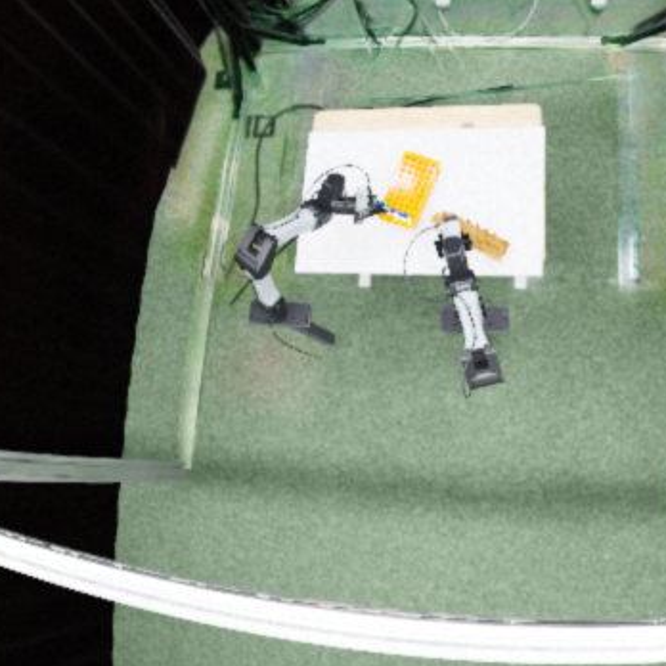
Am I right that the surface at 333,282 is closer to the camera than the surface at 85,62, or not?
A. No
B. Yes
A
Tell me how far into the scene the orange plastic test tube rack at pixel 412,180 sits, measured from the camera.
A. 577 cm
B. 134 cm
C. 354 cm
D. 218 cm
D
Depth check: is the surface at 198,320 in front of the surface at 636,324 from the camera's point of view?
A. Yes
B. No
B
How much is the distance from the orange plastic test tube rack at pixel 412,180 to the surface at 636,324?
A. 50 cm
B. 105 cm
B
